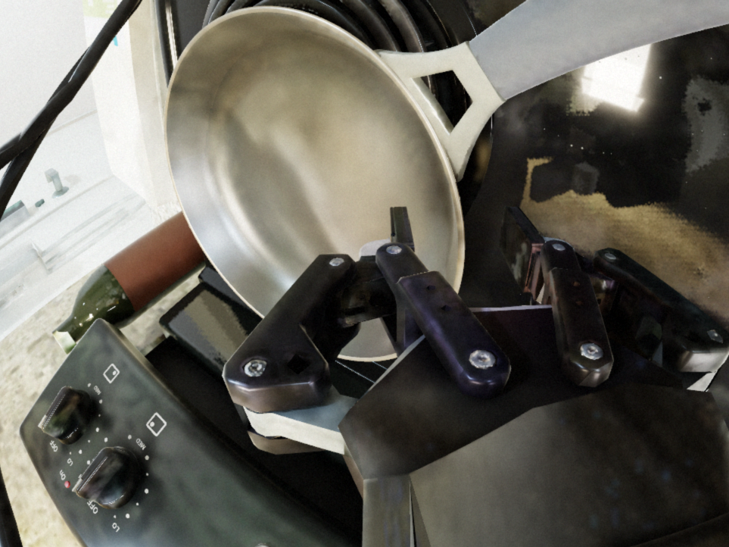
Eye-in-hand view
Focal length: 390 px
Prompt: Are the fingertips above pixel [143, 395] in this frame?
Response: Yes.

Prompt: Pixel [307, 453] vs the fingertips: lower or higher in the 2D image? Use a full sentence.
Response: In the 2D image, pixel [307, 453] appears lower than the fingertips.

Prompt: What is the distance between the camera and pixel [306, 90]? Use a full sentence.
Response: The estimated depth of pixel [306, 90] from the camera is 190 mm.

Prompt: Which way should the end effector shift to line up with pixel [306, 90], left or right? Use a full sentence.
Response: From the hand's current position, pixel [306, 90] is to the left.

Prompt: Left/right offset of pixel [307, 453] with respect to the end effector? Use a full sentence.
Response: Lining my fingers up with pixel [307, 453] takes a sideways move of 95 mm left.

